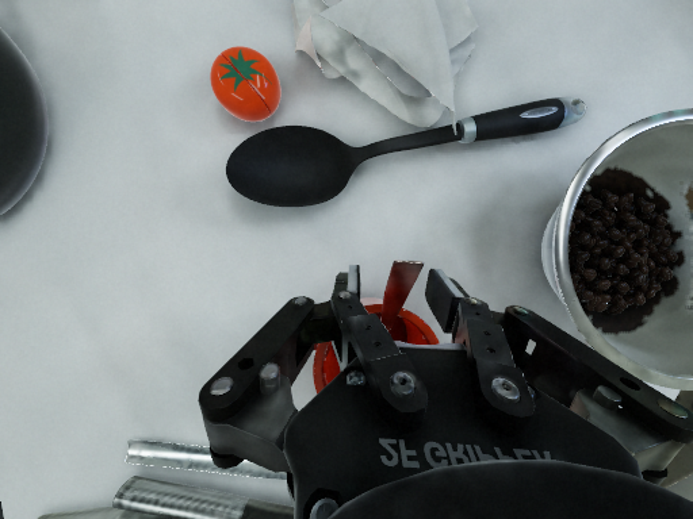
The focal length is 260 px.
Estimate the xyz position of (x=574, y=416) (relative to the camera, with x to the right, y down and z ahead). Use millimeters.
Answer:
(61, 42, 70)

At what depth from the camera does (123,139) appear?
0.871 ft

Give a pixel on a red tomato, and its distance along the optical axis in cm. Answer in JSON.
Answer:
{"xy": [237, 83], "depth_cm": 22.3}

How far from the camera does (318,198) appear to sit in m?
0.249

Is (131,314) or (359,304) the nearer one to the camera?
(359,304)

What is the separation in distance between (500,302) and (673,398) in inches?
7.74

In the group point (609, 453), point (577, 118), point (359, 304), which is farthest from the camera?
point (577, 118)

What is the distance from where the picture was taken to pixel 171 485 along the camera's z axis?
10.16 inches

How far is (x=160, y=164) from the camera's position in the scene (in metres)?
0.265

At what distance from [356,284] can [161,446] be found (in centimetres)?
28.8

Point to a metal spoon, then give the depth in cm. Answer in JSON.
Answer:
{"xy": [399, 277], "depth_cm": 14.4}

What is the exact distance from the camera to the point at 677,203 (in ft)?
0.786

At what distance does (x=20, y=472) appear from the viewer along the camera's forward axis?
0.267 meters

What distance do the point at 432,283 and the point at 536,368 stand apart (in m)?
0.064

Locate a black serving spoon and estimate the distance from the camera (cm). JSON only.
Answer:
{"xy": [311, 168], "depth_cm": 26.2}

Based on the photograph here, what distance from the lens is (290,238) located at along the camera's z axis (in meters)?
0.265

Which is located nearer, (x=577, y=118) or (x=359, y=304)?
(x=359, y=304)

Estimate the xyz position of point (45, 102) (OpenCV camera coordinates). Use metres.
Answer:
(-0.298, -0.156, 0.262)

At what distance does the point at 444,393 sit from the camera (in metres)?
0.075

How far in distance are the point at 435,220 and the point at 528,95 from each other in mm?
156
